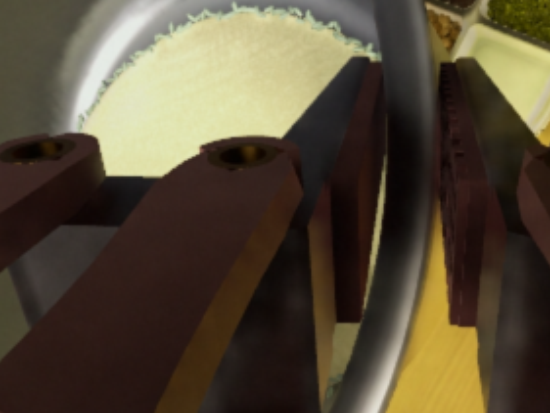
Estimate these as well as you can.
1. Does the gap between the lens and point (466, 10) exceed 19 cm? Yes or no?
Yes
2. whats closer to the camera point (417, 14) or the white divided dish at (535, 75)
Point (417, 14)
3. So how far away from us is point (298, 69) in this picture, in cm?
20.6 cm
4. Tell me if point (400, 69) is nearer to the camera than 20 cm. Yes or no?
Yes
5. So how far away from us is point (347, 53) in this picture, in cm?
20.0 cm
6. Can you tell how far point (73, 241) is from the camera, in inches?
2.0 in
